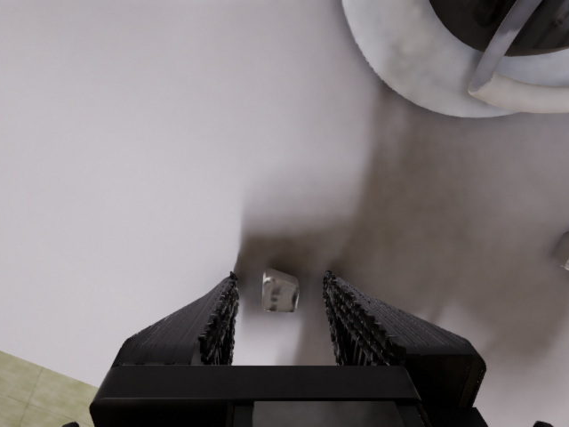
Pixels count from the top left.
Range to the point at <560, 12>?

That's 0.094 metres.

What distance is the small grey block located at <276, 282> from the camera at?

0.146 metres, roughly.

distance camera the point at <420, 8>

I'd say 0.103 metres.

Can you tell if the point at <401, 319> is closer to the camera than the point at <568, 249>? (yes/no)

Yes

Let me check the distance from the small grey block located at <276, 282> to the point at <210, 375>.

Estimated: 0.079 metres.

